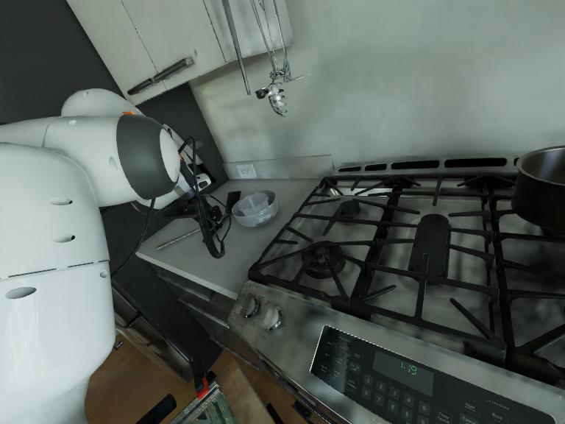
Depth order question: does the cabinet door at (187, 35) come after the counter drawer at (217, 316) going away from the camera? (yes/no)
no
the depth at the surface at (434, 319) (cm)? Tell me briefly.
The depth of the surface at (434, 319) is 43.3 cm.
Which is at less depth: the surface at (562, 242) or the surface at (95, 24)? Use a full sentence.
Comparing the surface at (562, 242) and the surface at (95, 24), the smaller distance from the camera belongs to the surface at (562, 242).
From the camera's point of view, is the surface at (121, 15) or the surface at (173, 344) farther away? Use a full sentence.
Of the surface at (173, 344) and the surface at (121, 15), the camera is farther from the surface at (173, 344).
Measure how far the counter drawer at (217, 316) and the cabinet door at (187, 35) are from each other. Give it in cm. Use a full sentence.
The 3D distance between the counter drawer at (217, 316) and the cabinet door at (187, 35) comes to 95.2 cm.
